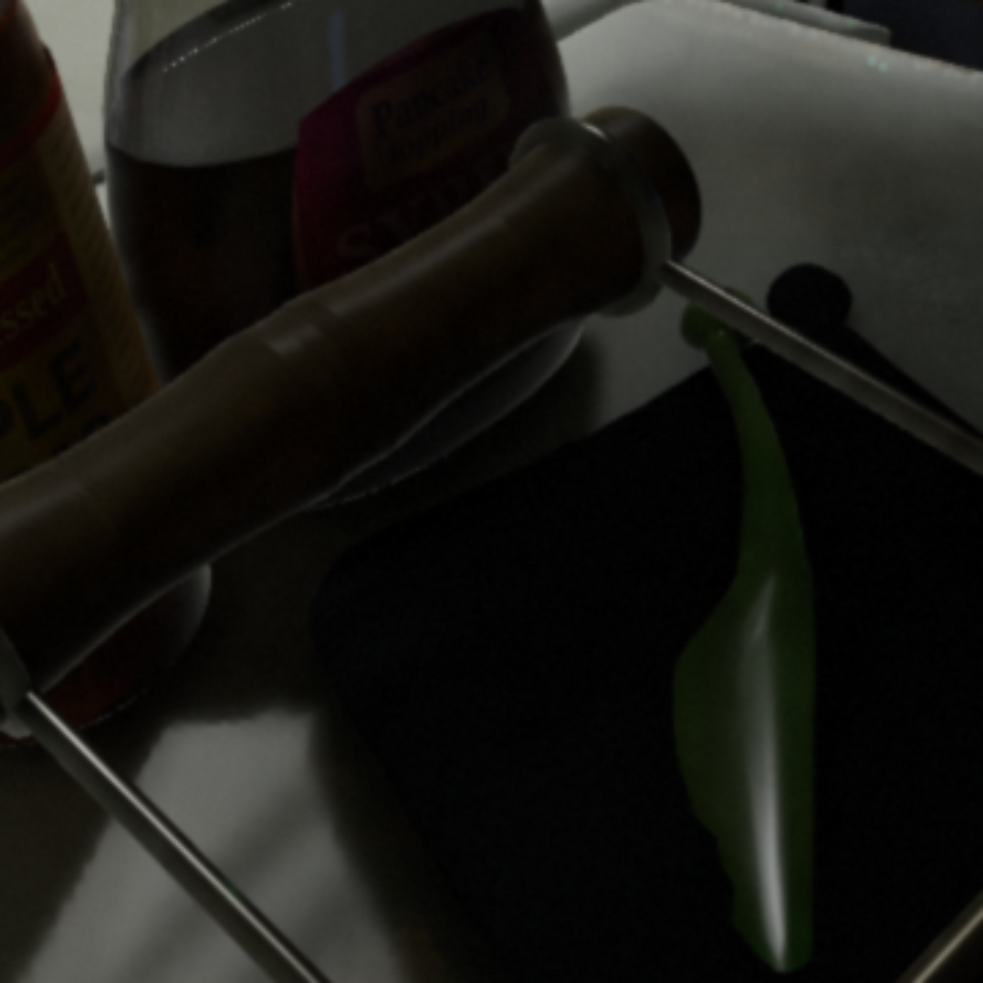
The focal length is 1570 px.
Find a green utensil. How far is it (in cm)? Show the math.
Location: (732, 770)
Edges: (692, 636), (815, 636)
Size in the image = 815 - 692 = 123 px
Real size: about 1.9 cm
Depth = focal length * real size / size in the image = 1570 * 1.9 / 123 = 24.3 cm
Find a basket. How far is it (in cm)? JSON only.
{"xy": [628, 190], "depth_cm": 15.7}
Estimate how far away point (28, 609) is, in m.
0.13
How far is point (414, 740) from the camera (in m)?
0.23
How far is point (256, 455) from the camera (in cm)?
13.9
